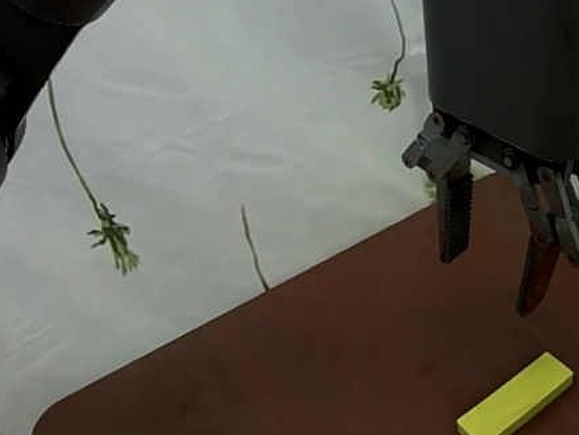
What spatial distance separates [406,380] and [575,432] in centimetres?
13.6

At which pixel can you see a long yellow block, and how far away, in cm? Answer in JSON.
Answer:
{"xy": [515, 412], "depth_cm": 32.9}

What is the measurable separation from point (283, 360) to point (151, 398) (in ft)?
0.42

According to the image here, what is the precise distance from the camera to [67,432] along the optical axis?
1.505ft

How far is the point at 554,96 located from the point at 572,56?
0.02 metres

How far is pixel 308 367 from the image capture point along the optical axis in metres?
0.44

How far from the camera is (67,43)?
20.6 centimetres

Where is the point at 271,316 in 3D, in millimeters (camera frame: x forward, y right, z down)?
(508, -17, 93)

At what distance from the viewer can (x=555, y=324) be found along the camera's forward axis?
392mm

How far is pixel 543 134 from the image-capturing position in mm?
208

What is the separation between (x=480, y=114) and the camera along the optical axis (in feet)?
0.76

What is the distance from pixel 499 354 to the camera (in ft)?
1.28

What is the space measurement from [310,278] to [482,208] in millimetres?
193

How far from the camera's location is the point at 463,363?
0.39m

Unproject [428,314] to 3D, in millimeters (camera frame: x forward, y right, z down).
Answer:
(448, 119, 82)
